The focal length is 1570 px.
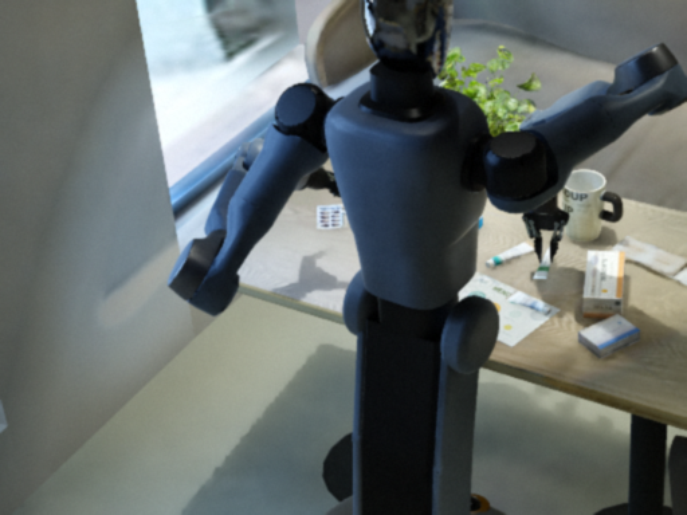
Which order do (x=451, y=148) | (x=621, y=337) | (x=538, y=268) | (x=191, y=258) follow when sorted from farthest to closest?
(x=538, y=268) > (x=621, y=337) > (x=191, y=258) > (x=451, y=148)

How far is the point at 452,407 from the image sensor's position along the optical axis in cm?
289.0

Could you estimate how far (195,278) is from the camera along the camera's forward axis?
2739 mm

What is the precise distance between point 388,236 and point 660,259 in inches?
30.85

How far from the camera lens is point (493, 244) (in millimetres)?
3334

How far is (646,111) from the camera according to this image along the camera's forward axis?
8.798ft

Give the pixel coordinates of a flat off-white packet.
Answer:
(639,248)

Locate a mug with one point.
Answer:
(578,191)

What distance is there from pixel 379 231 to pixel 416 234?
7.4cm

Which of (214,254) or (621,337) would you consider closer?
(214,254)

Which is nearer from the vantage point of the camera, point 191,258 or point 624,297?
point 191,258

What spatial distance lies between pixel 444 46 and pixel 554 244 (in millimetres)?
724

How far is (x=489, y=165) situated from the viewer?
2.556 metres

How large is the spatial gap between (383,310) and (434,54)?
0.523m

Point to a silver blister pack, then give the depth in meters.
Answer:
(328, 217), 3.466 meters

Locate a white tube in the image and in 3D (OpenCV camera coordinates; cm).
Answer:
(527, 301), at (36.9, 8.7, 313.8)

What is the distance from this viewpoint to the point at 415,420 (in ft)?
9.549

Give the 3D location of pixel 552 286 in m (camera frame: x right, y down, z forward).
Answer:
(0.425, 0.059, 3.193)

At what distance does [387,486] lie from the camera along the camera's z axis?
3.014 meters

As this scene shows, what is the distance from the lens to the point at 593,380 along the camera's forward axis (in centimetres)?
293.7

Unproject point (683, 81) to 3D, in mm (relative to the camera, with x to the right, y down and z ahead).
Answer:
(589, -306, 2715)
